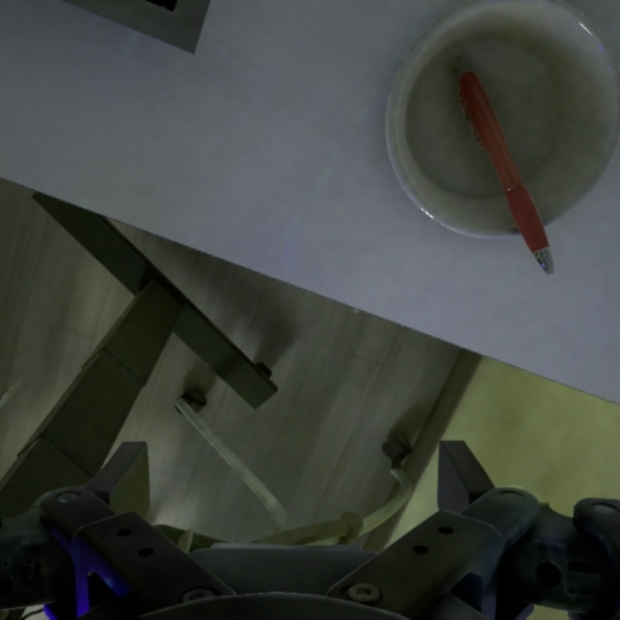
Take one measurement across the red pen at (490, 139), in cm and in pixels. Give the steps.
Real size ≈ 13.9 cm
Edge pixels: (455, 59), (549, 274)
Size in the image = sqrt((549 - 455)^2 + (274 - 59)^2) = 235 px
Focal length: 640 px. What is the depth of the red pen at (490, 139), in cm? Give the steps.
Depth = focal length * real size / size in the image = 640 * 13.9 / 235 = 37.9 cm
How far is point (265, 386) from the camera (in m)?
1.33
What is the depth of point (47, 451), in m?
0.68
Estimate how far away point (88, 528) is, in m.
0.12
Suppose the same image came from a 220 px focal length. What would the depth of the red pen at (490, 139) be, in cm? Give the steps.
Depth = focal length * real size / size in the image = 220 * 13.9 / 235 = 13.0 cm
